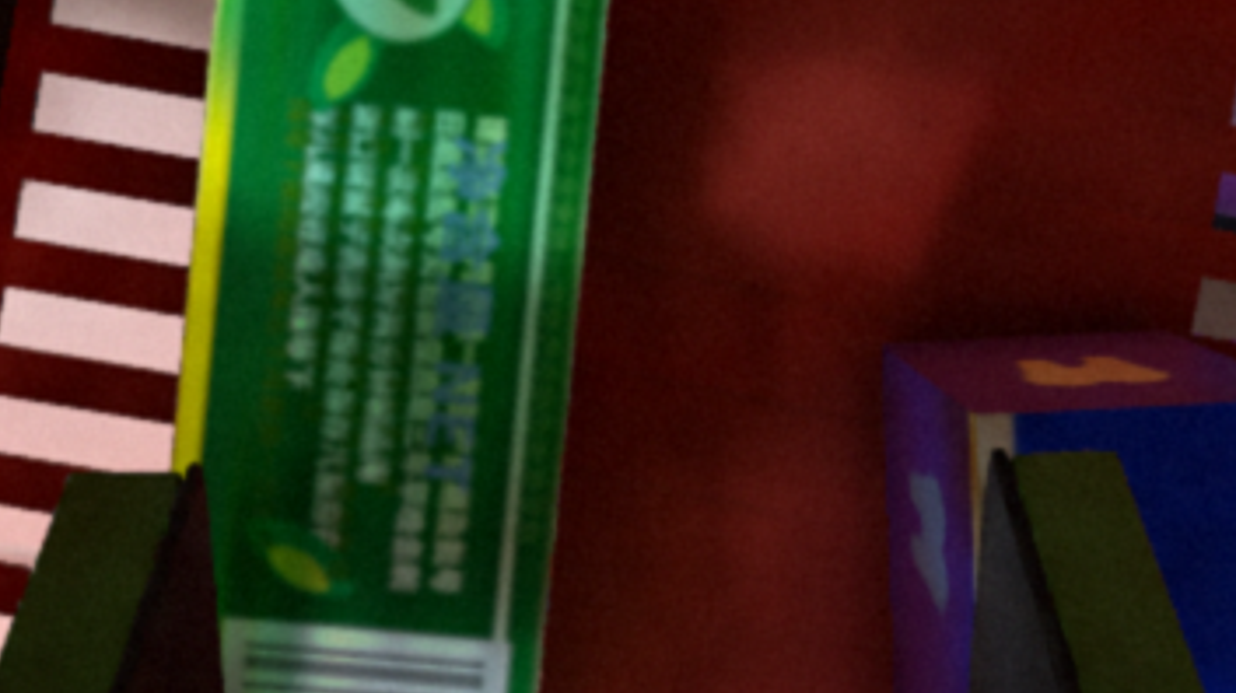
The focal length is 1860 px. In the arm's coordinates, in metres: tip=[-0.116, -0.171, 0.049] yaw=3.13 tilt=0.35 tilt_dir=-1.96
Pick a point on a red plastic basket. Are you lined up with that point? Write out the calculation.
Red plastic basket: at (912, 187)
Where the gripper would land: (494, 408)
Gap right in the image ~ 0.064 m
Gap up in the image ~ 0.020 m
Image right, in the arm's axes = (cos(yaw), sin(yaw)) = (cos(3.13), sin(3.13)) = (-1.000, 0.012)
Image up, in the arm's axes = (-sin(yaw), cos(yaw)) = (-0.012, -1.000)
Move = gap right * image right + gap up * image up = 0.064 * (-1.000, 0.012) + 0.020 * (-0.012, -1.000) = (-0.064, -0.019) m
New position = tip + move = (-0.116, -0.171) + (-0.064, -0.019) = (-0.180, -0.190) m
Distance to move = sqrt((-0.064)**2 + (-0.019)**2) = 0.067 m
Lined up (within 0.02 m)? 0.067 >= 0.02, so no
